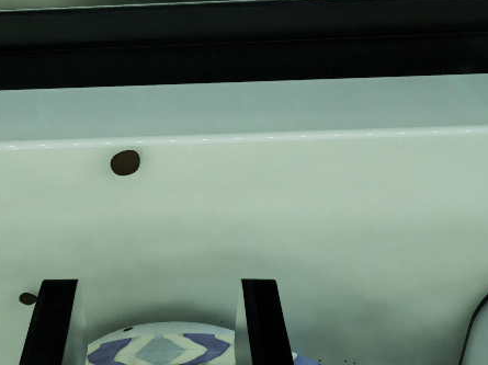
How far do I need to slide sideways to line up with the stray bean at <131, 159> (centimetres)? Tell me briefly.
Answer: My estimate is 0.9 cm to the left.
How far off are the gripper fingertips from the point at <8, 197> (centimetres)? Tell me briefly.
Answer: 8.8 cm.
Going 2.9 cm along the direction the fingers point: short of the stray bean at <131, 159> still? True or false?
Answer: True
